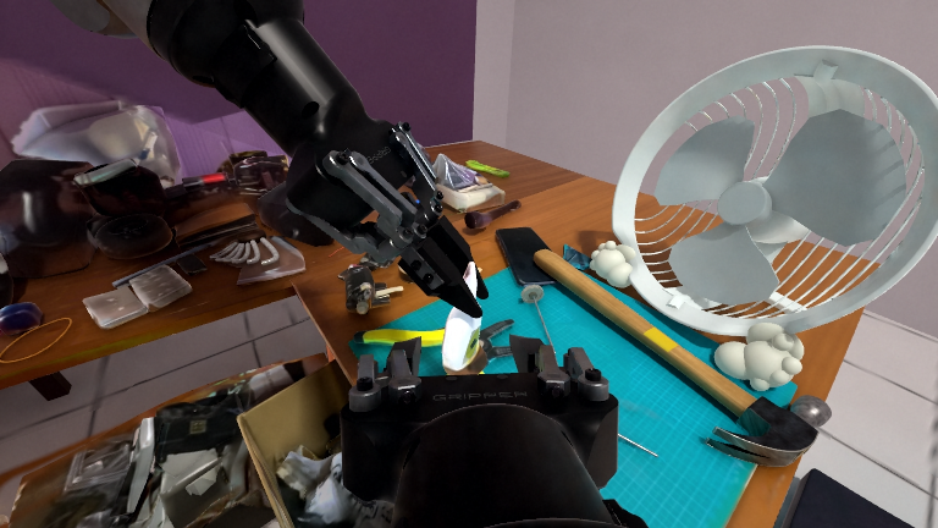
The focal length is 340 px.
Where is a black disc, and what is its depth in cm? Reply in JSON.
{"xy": [116, 234], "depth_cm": 47.2}
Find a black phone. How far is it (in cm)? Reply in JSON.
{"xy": [518, 257], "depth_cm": 48.1}
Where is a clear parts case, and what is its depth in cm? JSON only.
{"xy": [158, 289], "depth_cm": 41.5}
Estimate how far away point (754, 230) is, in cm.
36.2
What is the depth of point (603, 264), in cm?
44.0
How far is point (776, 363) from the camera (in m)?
0.293
